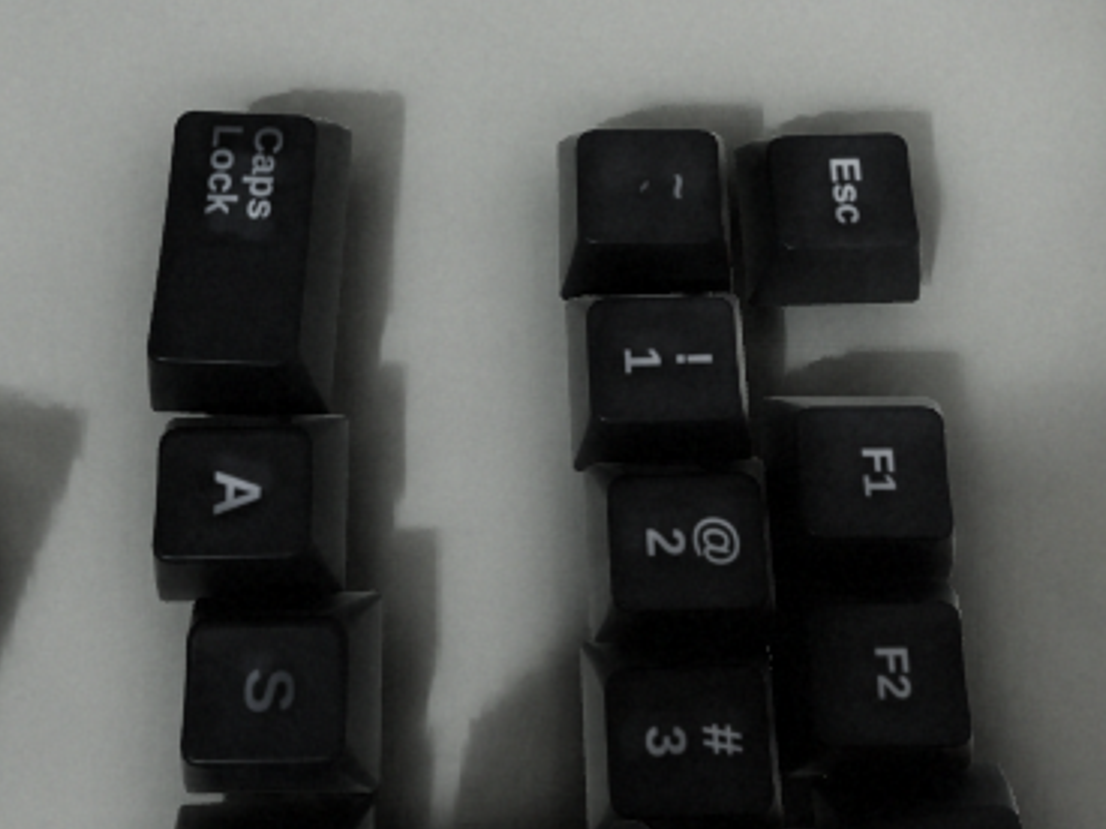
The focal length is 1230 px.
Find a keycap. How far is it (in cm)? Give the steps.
Location: (635, 343)
Opposite edges: (568, 383), (744, 375)
Size in the image = sqrt((744 - 568)^2 + (383 - 375)^2) = 176 px
Actual size: about 1.8 cm
Depth = focal length * actual size / size in the image = 1230 * 1.8 / 176 = 12.6 cm
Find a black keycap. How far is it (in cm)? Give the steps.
Location: (278, 701)
Opposite edges: (183, 692), (380, 692)
Size in the image = 380 - 183 = 197 px
Actual size: about 1.8 cm
Depth = focal length * actual size / size in the image = 1230 * 1.8 / 197 = 11.2 cm
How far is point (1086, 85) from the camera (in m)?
0.14
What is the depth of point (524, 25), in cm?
14.4
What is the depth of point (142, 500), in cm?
12.8
